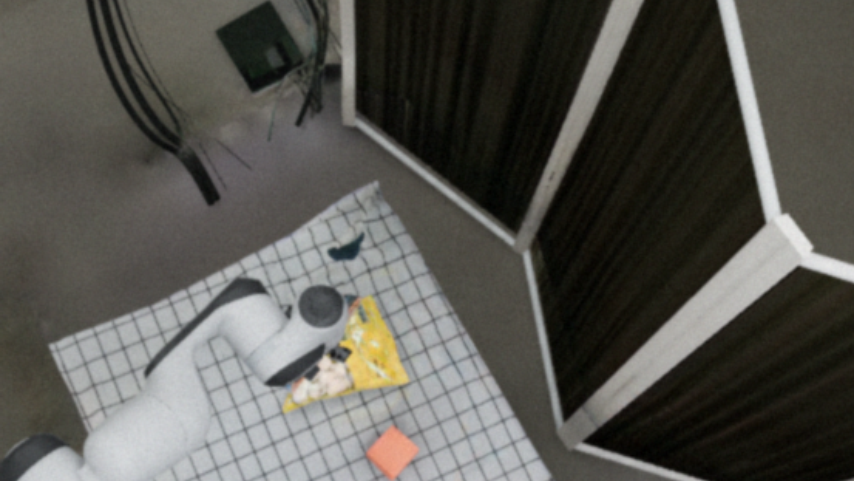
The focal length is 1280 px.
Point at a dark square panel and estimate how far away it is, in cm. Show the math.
Pixel: (271, 48)
Edge pixels: (234, 65), (288, 32)
Apparent size = √((288 - 234)² + (65 - 32)²) = 63 px
Real size ≈ 16.3 cm
Distance from the camera = focal length × real size / apparent size = 1280 × 16.3 / 63 = 331.2 cm
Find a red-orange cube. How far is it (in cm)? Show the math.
Pixel: (397, 444)
Edge pixels: (378, 468), (406, 437)
Apparent size = √((406 - 378)² + (468 - 437)²) = 42 px
Real size ≈ 7.6 cm
Distance from the camera = focal length × real size / apparent size = 1280 × 7.6 / 42 = 231.6 cm
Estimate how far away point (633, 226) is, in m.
2.122
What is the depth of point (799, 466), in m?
2.552
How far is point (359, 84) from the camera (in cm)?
301.4
